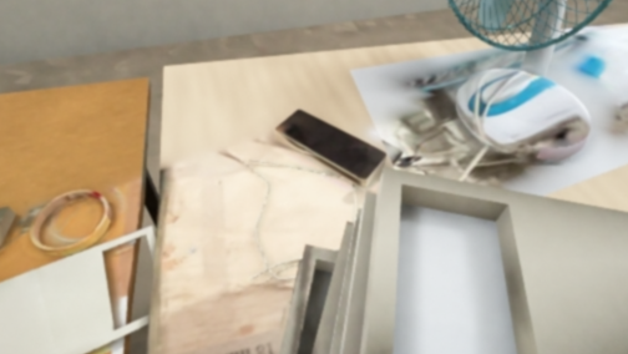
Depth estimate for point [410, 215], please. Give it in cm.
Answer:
Roughly 19.6 cm.
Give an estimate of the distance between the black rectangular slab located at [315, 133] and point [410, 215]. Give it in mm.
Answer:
Straight line: 365 mm.
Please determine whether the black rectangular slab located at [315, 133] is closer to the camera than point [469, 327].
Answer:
No
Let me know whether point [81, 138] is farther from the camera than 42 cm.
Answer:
Yes
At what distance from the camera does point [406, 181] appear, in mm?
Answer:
190 mm, roughly.
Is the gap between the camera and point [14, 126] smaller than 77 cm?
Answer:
Yes
